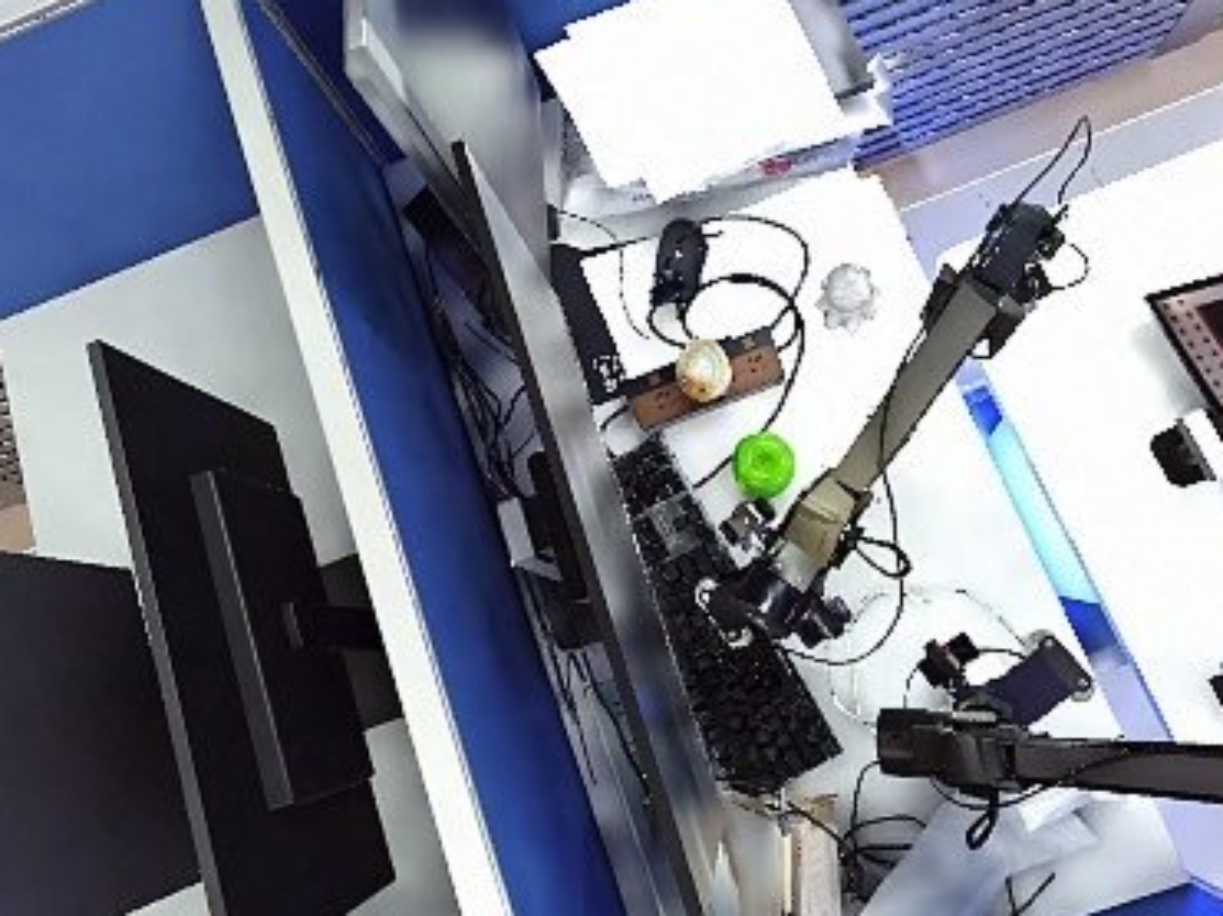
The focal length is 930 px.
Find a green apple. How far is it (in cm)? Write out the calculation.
Position in the image: (756, 453)
Endpoints: (740, 441), (787, 488)
Apparent size = √((787 - 740)² + (488 - 441)²) = 66 px
Physical size ≈ 7.9 cm
Depth = focal length × physical size / apparent size = 930 × 7.9 / 66 = 111.3 cm
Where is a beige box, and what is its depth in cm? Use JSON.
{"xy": [792, 884], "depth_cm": 94.9}
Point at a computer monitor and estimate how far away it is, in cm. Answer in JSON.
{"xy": [542, 532], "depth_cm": 83.2}
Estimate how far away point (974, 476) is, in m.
1.127
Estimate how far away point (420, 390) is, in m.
1.052
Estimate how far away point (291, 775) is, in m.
0.840
